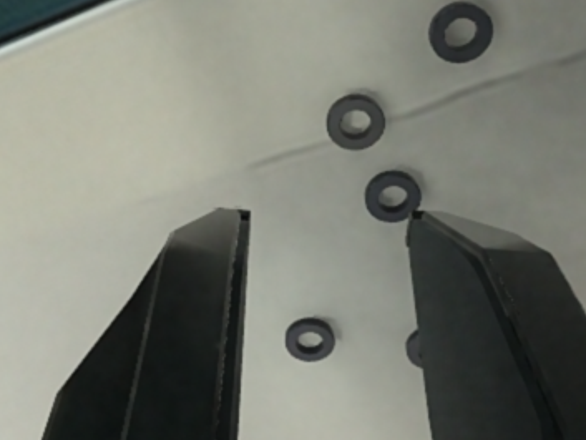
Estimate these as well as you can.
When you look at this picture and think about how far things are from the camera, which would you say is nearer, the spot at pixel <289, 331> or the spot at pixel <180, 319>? The spot at pixel <180, 319> is nearer.
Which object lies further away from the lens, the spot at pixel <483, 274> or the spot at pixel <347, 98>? The spot at pixel <347, 98> is further.
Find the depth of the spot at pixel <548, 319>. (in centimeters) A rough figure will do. Roughly 7 centimetres from the viewpoint.
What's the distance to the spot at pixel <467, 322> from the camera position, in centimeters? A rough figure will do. The depth is 8 centimetres.
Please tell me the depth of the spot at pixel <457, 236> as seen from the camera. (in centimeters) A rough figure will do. 9 centimetres from the camera.
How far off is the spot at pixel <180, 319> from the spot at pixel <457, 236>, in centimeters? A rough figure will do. Approximately 4 centimetres.
